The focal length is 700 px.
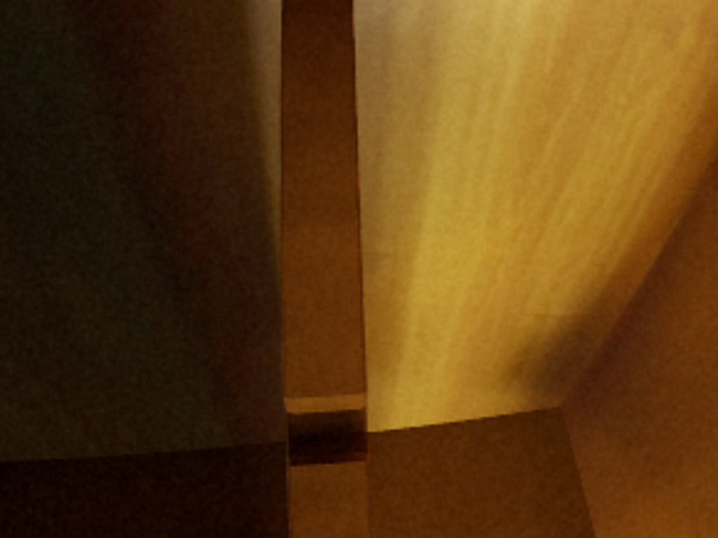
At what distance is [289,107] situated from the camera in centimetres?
12.7

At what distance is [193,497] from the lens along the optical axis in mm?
1174

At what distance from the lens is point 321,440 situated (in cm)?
12.1

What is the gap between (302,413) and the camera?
0.396 feet

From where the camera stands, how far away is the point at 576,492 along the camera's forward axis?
1.19 meters

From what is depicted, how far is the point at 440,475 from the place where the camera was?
1.21 meters

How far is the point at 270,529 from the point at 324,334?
1.13 meters

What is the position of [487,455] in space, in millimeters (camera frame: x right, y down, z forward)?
(234, 341, 1229)

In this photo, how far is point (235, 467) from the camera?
3.964 ft

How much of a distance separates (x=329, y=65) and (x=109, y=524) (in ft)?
3.96

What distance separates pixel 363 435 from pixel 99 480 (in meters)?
1.22

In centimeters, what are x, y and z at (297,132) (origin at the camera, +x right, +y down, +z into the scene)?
(-1.1, -2.5, 12.6)

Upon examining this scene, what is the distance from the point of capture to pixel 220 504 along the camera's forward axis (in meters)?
1.17

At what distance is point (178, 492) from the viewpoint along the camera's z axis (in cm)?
117.8

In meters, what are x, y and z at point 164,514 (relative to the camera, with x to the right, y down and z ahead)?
(-0.349, 0.434, 1.153)
